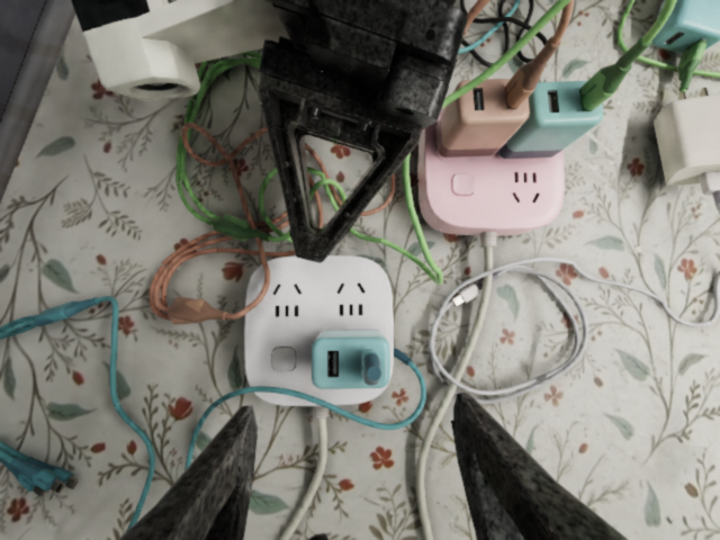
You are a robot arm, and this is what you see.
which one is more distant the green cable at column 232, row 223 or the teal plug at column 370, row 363 the green cable
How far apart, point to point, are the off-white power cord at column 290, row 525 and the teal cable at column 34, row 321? 0.230 metres
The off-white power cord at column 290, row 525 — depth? 0.221 metres
